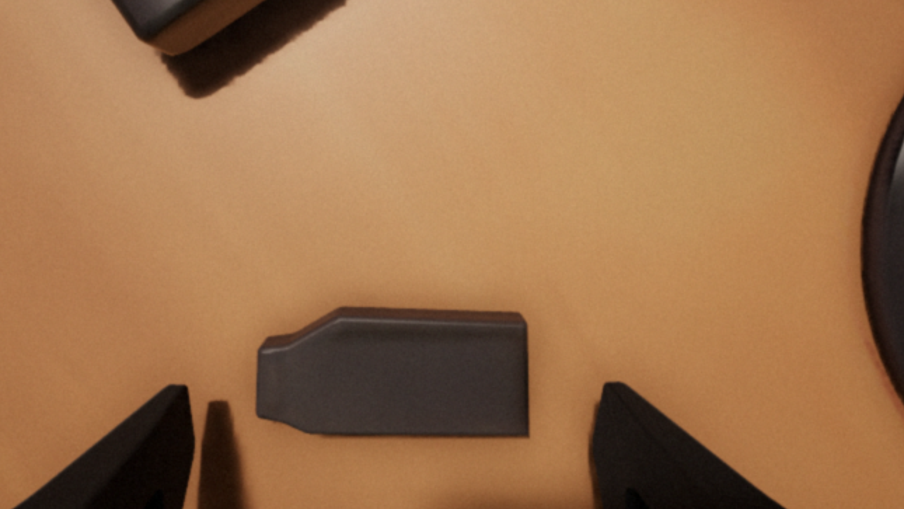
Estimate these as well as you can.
Operator check: the small plastic adapter near (459, 379) left or right of TCP? Reply in plain English. Right, as far as I can tell.
Measure the gap from the fingertips to the point at (454, 131). Answer in inches. Reply in plain English. Roughly 1.9 in.
Calculate the tool-frame translation, excluding approach, that aligns the gripper with the point at (826, 480). Answer in inches. Reply in plain English. That's 3.1 in to the right and 0.9 in down.
Please say whether the point at (747, 459) lies to the right of the robot's hand. Yes or no? yes
How much does the wrist need to advance for the fingertips to be even with the small plastic adapter near (459, 379)? Answer in inches. Reply in plain English. The small plastic adapter near (459, 379) is 0.3 in ahead.
In the wrist-mounted camera's frame, is an up or a down shift needed to point at the point at (747, 459)? Reply in plain English. Shift down.
